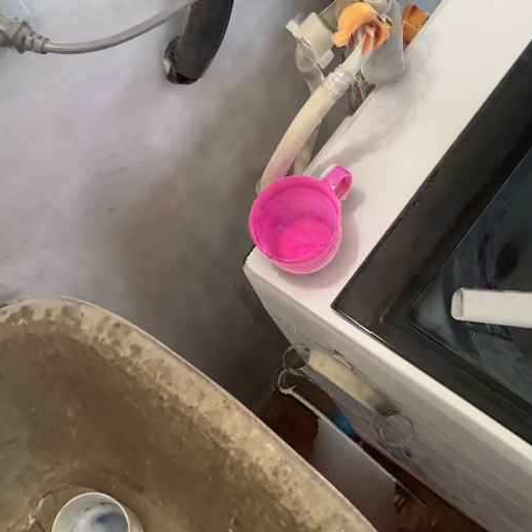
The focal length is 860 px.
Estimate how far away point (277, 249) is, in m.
0.789
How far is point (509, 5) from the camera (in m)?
0.800
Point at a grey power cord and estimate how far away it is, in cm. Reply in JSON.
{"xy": [14, 36], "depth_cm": 63.5}
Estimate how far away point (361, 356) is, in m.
0.756
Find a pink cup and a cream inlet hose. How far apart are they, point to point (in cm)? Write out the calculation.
Pink cup: pixel (280, 221), depth ≈ 79.0 cm
Cream inlet hose: pixel (321, 94), depth ≈ 70.3 cm
Offset in the image plane ≈ 9.9 cm
Depth offset = 79.0 − 70.3 = 8.7 cm
Straight-line distance = √(offset in the image plane² + depth offset²) = √(9.9² + 8.7²) = 13.2 cm
